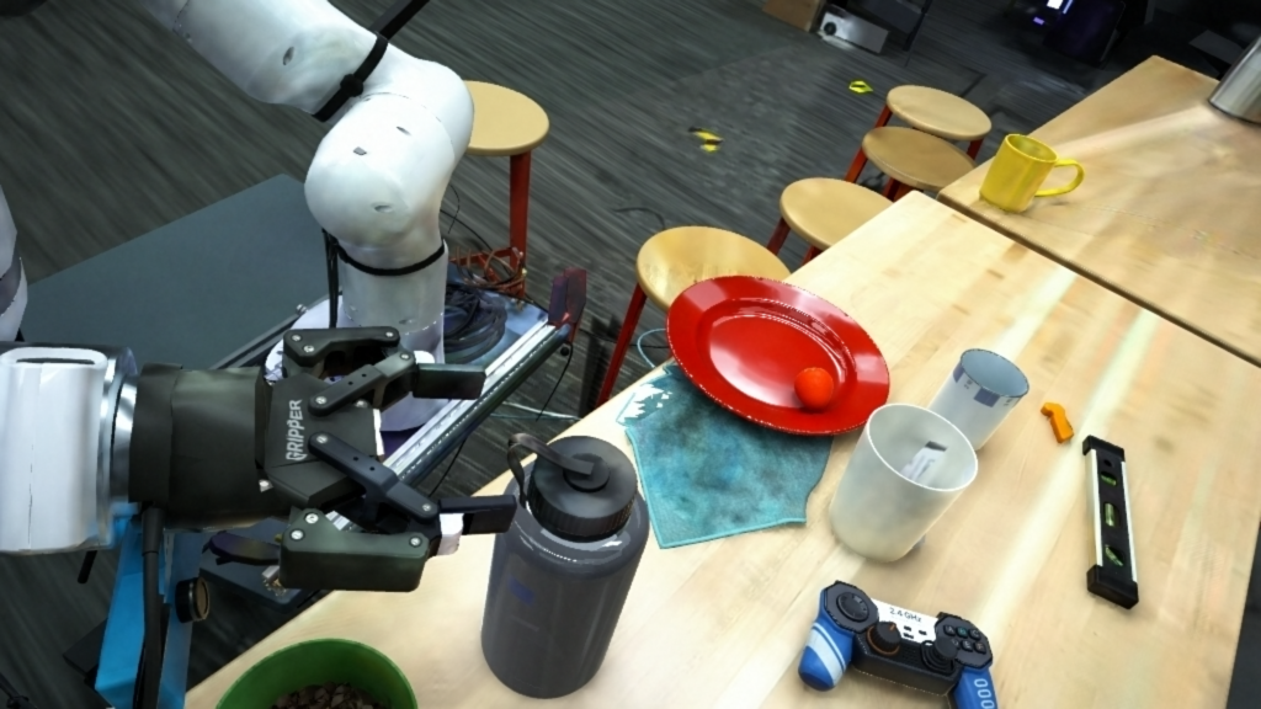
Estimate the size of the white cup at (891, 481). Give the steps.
Actual span ≈ 14.4 cm
Edges: (840, 540), (946, 420)
Span in pixels = √((946 - 840)² + (540 - 420)²) = 160 px
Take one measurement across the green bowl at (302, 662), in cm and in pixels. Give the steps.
Actual span ≈ 9.4 cm
Edges: (242, 673), (403, 673)
Span in pixels = 403 - 242 = 161 px
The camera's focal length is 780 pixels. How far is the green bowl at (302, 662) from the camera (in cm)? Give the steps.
Distance = focal length · actual span / span in pixels = 780 · 9.4 / 161 = 45.5 cm
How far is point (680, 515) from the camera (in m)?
0.705
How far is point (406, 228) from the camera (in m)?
0.688
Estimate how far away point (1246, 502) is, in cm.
88.0
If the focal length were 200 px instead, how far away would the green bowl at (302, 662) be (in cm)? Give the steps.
Distance = focal length · actual span / span in pixels = 200 · 9.4 / 161 = 11.7 cm
